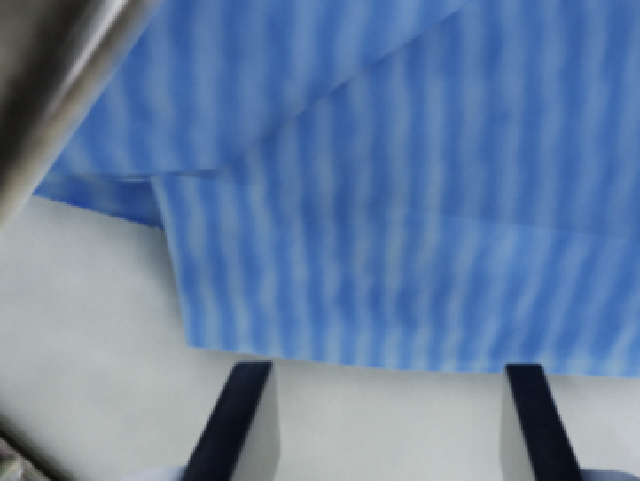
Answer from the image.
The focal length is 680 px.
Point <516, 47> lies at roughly 111 mm from the camera.
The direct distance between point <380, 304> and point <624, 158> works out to 56 mm.
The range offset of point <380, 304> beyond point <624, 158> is 27 mm.
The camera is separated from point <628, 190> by 115 mm.
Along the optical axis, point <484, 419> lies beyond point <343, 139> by 39 mm.
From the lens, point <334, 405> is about 164 mm away.
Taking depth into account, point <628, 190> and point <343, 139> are 52 mm apart.
